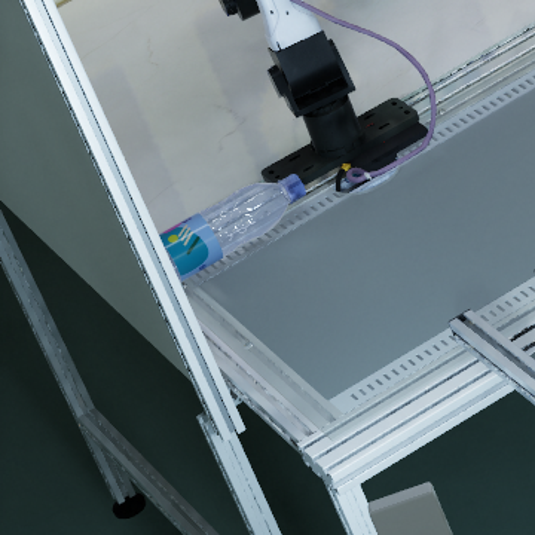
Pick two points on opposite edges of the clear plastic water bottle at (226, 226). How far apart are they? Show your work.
True size ≈ 5.7 cm
Endpoints: (215, 205), (238, 246)
Apparent size = √((238 - 215)² + (246 - 205)²) = 47 px
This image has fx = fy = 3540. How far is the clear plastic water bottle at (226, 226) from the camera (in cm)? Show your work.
Depth = focal length × true size / apparent size = 3540 × 5.7 / 47 = 429.3 cm
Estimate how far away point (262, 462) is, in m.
5.334
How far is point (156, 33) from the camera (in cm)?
484.3
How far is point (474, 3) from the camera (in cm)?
462.0
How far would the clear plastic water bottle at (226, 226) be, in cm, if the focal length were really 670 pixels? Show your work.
Depth = focal length × true size / apparent size = 670 × 5.7 / 47 = 81.3 cm
